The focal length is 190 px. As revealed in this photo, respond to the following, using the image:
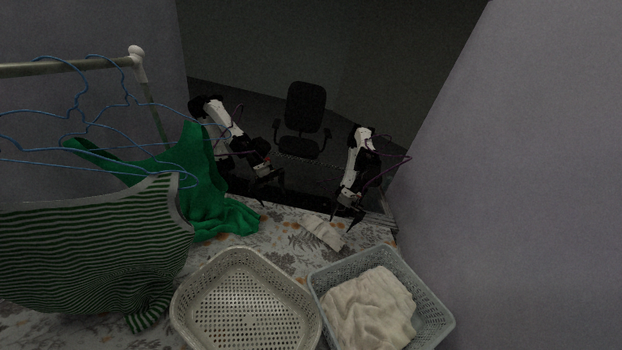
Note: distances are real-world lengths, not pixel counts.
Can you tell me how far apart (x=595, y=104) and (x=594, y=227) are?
238 mm

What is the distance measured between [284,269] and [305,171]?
2.196ft

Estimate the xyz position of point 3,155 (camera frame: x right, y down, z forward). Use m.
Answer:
(-0.711, -0.046, 0.431)

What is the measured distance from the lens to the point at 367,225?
91.5 cm

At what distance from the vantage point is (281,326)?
516 mm

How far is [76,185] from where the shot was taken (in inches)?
22.99

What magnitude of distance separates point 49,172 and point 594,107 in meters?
1.295

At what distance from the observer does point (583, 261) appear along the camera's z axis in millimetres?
336

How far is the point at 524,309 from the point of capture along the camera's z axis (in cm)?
40.1

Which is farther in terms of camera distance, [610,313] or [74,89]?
[74,89]

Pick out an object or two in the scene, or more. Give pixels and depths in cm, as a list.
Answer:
- blue empty hanger [9, 113]: 31.1 cm
- white cloth [316, 224]: 80.4 cm
- rectangular basket [416, 322]: 59.1 cm
- white oval basket [187, 320]: 48.3 cm

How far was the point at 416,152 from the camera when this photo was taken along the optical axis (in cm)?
94.5

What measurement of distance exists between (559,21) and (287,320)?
104.1 cm

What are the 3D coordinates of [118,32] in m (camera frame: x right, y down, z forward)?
(-0.629, -0.465, 0.609)

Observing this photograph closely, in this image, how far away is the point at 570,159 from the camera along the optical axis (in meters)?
0.382

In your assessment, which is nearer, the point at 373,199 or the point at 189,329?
the point at 189,329

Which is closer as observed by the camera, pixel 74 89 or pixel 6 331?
pixel 6 331

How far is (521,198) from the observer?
0.451m
